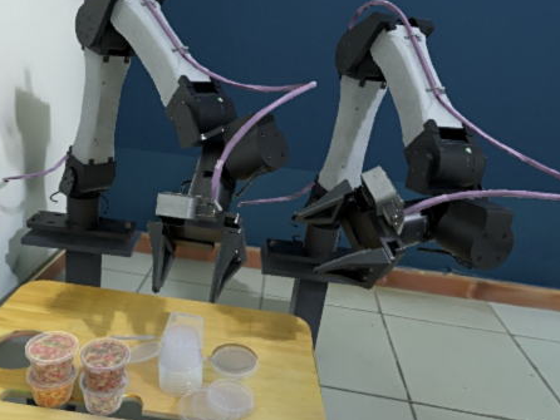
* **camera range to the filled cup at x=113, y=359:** 19.9 in
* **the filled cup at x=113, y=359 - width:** 1.8 in
